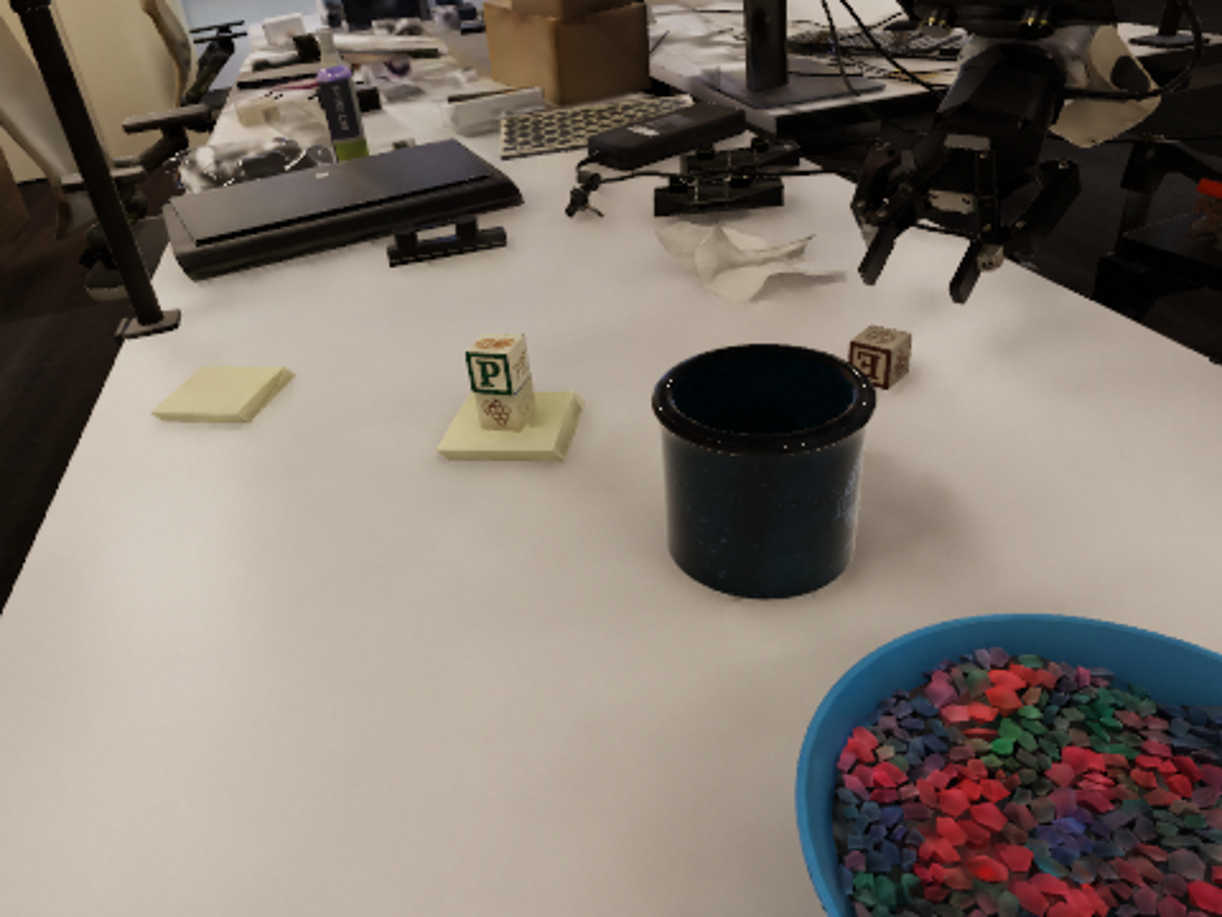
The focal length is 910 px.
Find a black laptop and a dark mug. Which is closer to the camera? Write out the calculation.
Black laptop: at (439, 179), depth ≈ 108.5 cm
Dark mug: at (765, 408), depth ≈ 49.1 cm
Comparison: 49.1 < 108.5
Closer: dark mug
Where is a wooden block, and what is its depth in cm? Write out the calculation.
Position in the image: (497, 375)
Edges: (466, 364), (528, 364)
Span in pixels = 528 − 466 = 62 px
Actual span ≈ 4.1 cm
Depth = focal length × actual span / span in pixels = 910 × 4.1 / 62 = 60.2 cm
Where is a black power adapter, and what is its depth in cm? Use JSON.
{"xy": [627, 154], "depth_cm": 112.1}
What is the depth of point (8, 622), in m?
0.51
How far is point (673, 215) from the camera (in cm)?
95.9
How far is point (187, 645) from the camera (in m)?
0.48
